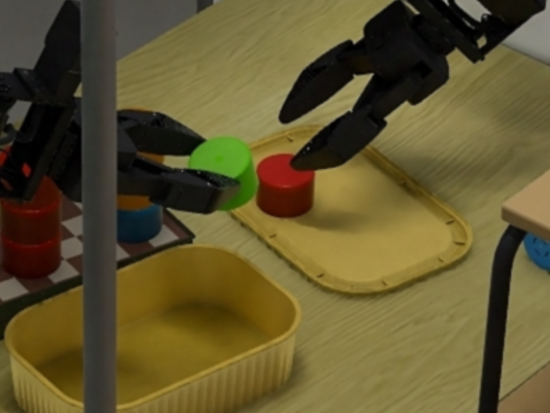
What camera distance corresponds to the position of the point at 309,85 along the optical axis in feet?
10.420

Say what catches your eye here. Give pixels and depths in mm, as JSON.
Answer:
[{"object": "yellow box lid", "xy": [371, 214], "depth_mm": 3192}, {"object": "red cylinder", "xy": [32, 234], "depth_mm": 3011}]

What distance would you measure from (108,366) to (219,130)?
1038mm

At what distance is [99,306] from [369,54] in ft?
2.952

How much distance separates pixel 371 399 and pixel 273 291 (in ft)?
0.422

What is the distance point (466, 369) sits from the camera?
9.899 feet

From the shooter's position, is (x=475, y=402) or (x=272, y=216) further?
(x=272, y=216)

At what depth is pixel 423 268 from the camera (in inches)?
123.39

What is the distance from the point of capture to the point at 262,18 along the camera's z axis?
3472 mm

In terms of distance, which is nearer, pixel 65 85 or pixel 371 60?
pixel 65 85

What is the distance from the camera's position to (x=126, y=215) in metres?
3.069

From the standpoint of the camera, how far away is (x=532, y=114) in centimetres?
334.5

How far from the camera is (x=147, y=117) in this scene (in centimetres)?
292.5

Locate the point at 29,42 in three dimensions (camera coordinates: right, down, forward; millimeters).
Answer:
(-338, -226, 4787)

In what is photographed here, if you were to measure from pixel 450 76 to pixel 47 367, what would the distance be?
603 millimetres

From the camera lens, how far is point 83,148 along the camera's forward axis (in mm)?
2189

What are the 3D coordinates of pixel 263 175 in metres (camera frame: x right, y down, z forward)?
(-0.010, -0.029, 3.174)

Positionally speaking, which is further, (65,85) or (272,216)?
(272,216)
